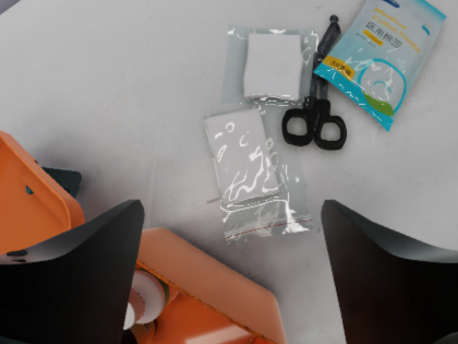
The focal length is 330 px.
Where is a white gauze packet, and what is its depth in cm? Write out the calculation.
Pixel: (267, 56)
Opposite edges: (225, 61), (315, 68)
Size in the image = sqrt((315 - 225)^2 + (68 - 61)^2) = 90 px
Real size: about 8.9 cm
Distance = focal length * real size / size in the image = 330 * 8.9 / 90 = 32.6 cm
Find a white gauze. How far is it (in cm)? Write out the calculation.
Pixel: (257, 163)
Opposite edges: (244, 108), (270, 235)
Size in the image = sqrt((270 - 244)^2 + (235 - 108)^2) = 130 px
Real size: about 12.3 cm
Distance = focal length * real size / size in the image = 330 * 12.3 / 130 = 31.2 cm
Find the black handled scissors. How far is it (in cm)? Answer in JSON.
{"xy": [321, 104], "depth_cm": 30.2}
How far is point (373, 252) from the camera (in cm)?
9.2
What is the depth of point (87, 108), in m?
0.332
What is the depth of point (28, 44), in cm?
35.0
